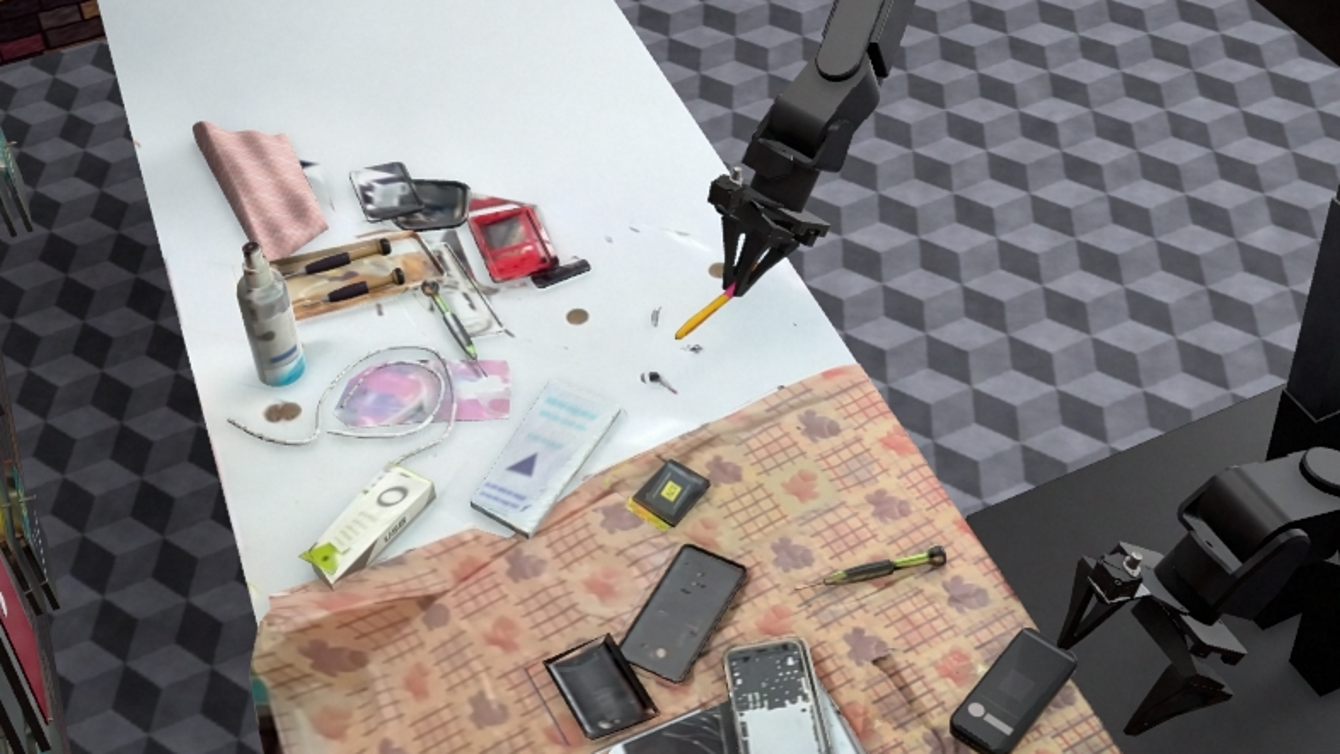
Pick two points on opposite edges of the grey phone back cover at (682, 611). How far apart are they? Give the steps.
Physical size ≈ 6.5 cm
Edges: (651, 592), (714, 630)
Apparent size = √((714 - 651)² + (630 - 592)²) = 74 px
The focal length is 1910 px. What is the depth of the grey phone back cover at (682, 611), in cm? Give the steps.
Distance = focal length × physical size / apparent size = 1910 × 6.5 / 74 = 167.8 cm
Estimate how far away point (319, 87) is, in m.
2.253
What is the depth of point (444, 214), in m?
2.057
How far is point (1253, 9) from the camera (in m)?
3.363
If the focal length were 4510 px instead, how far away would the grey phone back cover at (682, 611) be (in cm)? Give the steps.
Distance = focal length × physical size / apparent size = 4510 × 6.5 / 74 = 396.1 cm
